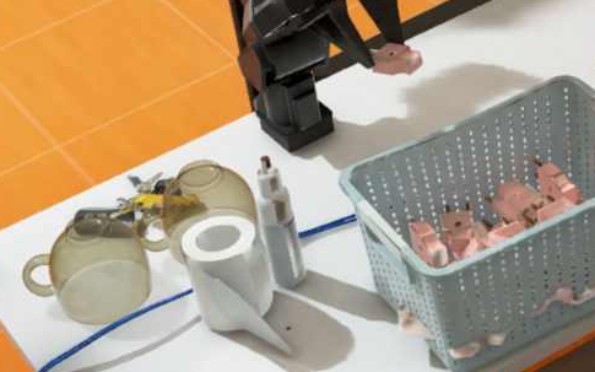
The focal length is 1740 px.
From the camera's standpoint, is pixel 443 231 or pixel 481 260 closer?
pixel 481 260

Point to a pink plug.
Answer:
[387, 59]

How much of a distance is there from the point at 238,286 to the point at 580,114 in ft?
1.215

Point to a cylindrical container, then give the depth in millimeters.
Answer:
(270, 216), 1661 millimeters

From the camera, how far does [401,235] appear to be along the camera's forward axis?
1.685m

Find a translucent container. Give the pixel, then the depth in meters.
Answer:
(92, 267), 1.686 meters

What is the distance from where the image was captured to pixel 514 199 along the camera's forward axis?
1.647 metres

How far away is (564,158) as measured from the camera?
5.692 ft

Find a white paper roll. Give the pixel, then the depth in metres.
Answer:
[245,279], 1.642 metres

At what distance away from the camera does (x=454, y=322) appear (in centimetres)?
154.1

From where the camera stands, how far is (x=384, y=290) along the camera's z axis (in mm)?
1666

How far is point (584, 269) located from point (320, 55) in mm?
396

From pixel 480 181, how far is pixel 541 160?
71mm

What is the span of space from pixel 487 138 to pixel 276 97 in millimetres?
281

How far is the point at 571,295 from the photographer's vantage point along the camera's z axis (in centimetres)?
159.1

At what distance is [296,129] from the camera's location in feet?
6.157

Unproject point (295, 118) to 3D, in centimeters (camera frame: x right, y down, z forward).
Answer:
(-0.3, -7.3, 186.9)

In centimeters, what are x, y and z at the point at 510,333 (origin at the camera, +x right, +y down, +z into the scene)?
(19.3, 13.3, 158.8)

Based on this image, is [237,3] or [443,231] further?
[237,3]

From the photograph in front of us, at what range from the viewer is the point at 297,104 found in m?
1.853

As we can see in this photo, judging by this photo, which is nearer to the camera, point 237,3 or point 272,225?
point 272,225
